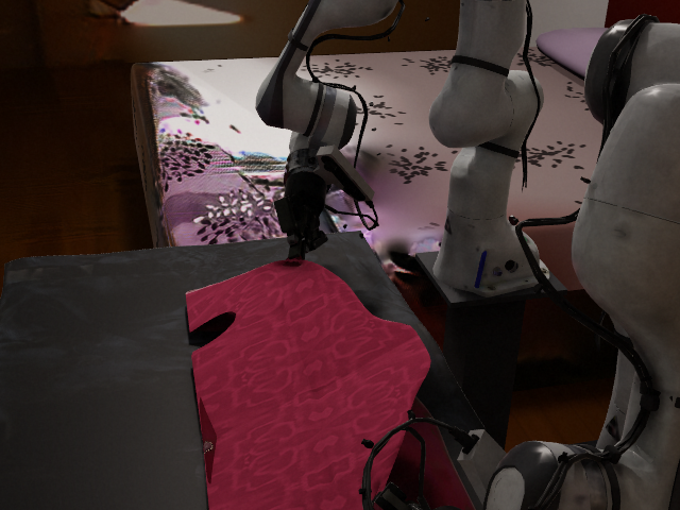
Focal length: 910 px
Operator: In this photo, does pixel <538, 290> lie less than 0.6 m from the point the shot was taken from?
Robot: Nope.
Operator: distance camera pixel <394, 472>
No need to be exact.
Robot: Estimated at 1.3 m.
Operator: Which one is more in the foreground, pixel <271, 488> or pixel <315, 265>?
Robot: Pixel <271, 488>.
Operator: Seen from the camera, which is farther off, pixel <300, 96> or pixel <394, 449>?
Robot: Farther: pixel <300, 96>
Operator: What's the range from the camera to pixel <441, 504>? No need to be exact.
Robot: Maybe 1.2 m.
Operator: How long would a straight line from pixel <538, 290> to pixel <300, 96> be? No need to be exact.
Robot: The distance is about 0.9 m.
